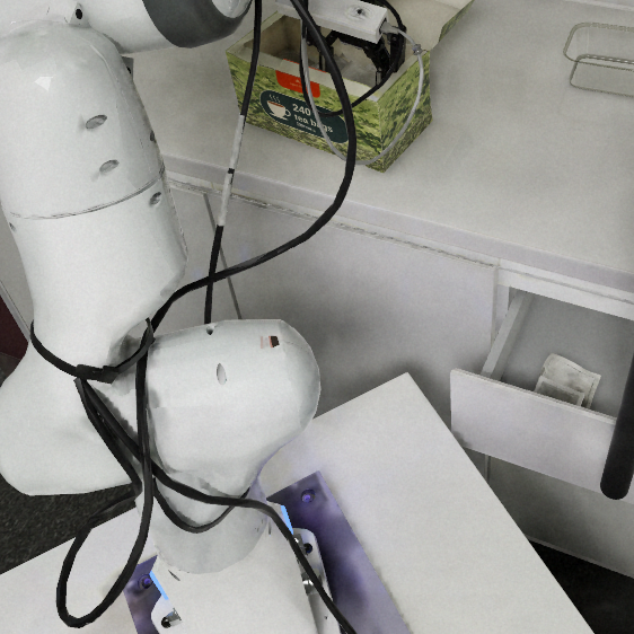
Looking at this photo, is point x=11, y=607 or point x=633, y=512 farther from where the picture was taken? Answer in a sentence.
Point x=633, y=512 is the farther one.
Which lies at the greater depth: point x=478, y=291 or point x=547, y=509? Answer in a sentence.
I'd go with point x=547, y=509.
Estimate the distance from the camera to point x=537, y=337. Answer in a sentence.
I'd say 4.0 ft.
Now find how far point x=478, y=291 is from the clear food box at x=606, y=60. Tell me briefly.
About 1.4 ft.
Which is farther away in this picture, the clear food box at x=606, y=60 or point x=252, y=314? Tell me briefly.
point x=252, y=314
